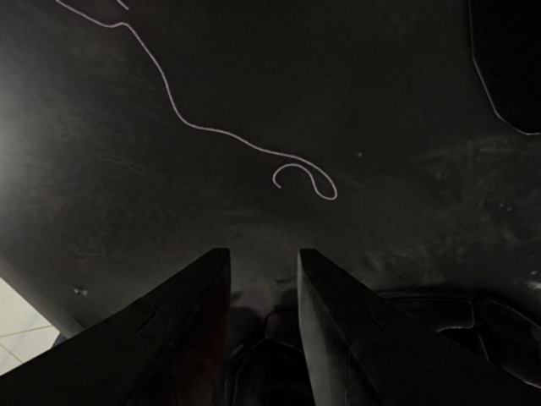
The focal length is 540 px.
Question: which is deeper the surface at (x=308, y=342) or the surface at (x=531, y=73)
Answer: surface at (x=531, y=73)

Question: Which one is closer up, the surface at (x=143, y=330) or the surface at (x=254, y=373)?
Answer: surface at (x=143, y=330)

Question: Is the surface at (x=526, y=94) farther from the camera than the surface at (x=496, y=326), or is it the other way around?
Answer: surface at (x=496, y=326)

